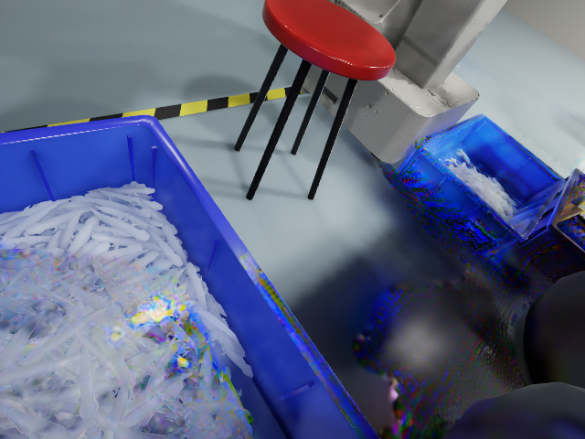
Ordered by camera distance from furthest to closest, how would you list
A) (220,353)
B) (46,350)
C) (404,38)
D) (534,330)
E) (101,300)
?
(404,38) > (534,330) > (220,353) > (101,300) > (46,350)

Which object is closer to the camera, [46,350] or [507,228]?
[46,350]

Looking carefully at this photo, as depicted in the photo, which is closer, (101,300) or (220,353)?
(101,300)

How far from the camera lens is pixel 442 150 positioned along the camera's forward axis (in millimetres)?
1271

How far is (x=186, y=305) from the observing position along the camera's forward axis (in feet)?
1.272

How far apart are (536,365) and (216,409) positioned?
2.510ft

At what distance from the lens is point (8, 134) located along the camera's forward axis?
335mm

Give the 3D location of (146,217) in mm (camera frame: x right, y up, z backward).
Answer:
(-210, 3, -438)

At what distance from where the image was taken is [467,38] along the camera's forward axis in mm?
906

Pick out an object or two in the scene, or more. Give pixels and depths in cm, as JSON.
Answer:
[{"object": "blue crate", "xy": [488, 152], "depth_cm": 133.8}]

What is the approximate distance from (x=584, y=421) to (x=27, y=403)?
67.5cm

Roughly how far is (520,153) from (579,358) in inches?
36.28

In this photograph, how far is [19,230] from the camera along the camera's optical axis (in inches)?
14.38

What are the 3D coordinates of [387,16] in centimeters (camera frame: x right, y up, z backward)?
(27.0, 58.0, -86.8)

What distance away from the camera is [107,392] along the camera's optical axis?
1.016ft

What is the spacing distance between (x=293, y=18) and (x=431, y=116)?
1.762ft

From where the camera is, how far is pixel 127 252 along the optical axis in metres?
0.384

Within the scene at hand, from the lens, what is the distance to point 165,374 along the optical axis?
334 mm
